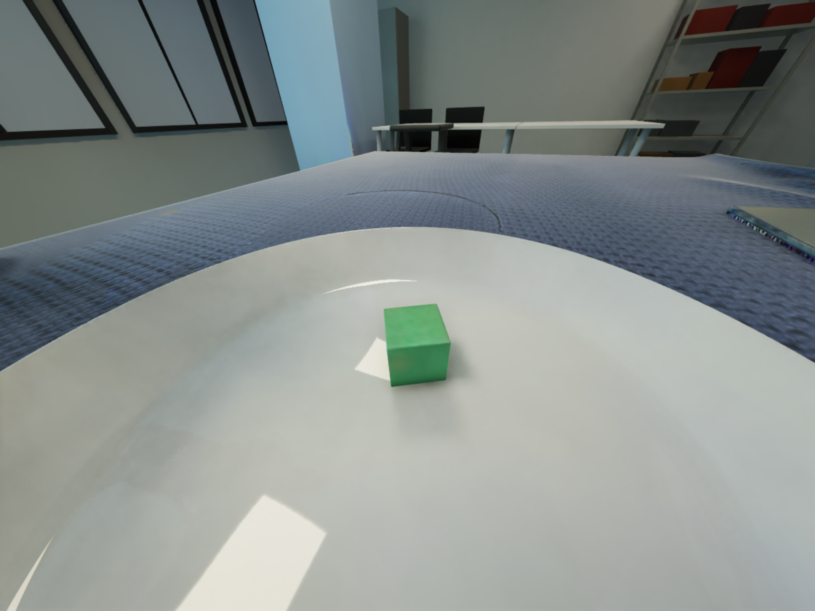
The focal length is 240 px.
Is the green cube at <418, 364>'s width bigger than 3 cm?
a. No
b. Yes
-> a. No
